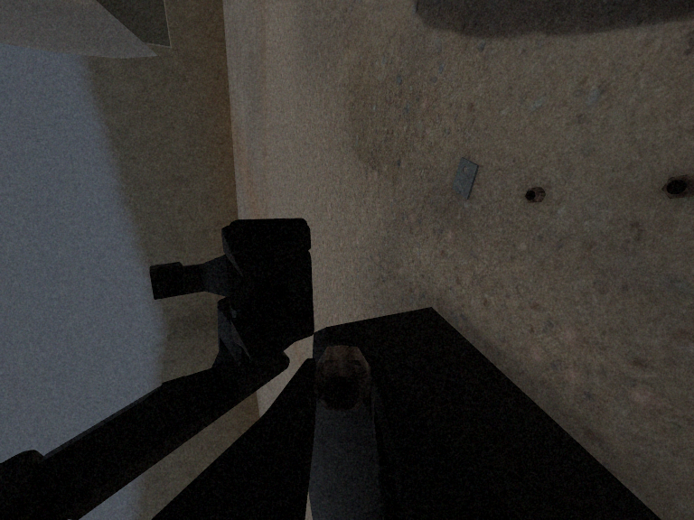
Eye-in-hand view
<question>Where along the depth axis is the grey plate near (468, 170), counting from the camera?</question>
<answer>482 mm</answer>
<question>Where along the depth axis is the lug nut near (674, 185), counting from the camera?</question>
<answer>266 mm</answer>
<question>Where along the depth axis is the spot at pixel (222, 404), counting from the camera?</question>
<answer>491 mm</answer>
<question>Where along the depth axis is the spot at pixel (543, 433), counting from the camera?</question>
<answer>332 mm</answer>
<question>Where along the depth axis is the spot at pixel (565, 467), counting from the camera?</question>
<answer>301 mm</answer>
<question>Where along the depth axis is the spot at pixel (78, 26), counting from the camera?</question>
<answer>440 mm</answer>
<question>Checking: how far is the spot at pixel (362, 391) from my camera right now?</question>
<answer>96 mm</answer>
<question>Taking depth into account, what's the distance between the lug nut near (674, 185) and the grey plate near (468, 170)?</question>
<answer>251 mm</answer>
